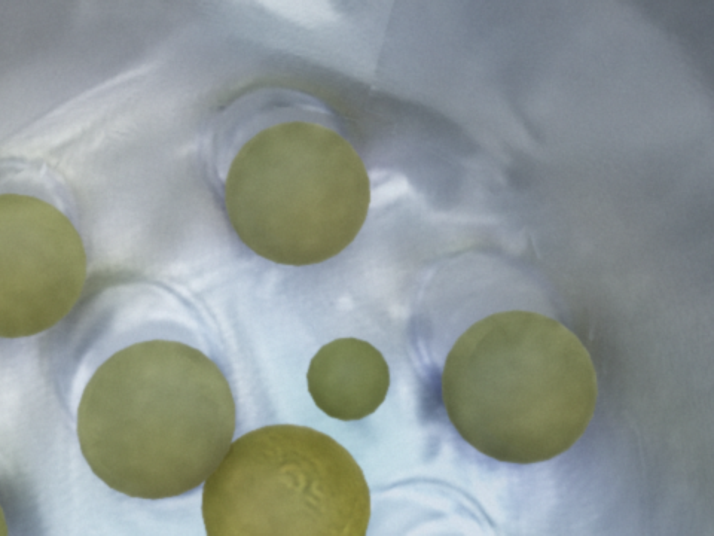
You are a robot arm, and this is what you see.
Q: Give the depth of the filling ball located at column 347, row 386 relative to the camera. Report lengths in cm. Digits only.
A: 20.9
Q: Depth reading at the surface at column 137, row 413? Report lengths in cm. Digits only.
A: 19.6
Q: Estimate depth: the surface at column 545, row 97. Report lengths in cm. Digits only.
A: 20.0
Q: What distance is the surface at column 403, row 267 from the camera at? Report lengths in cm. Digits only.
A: 23.9
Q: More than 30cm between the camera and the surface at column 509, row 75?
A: nope
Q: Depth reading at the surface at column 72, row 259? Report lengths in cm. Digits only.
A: 20.9
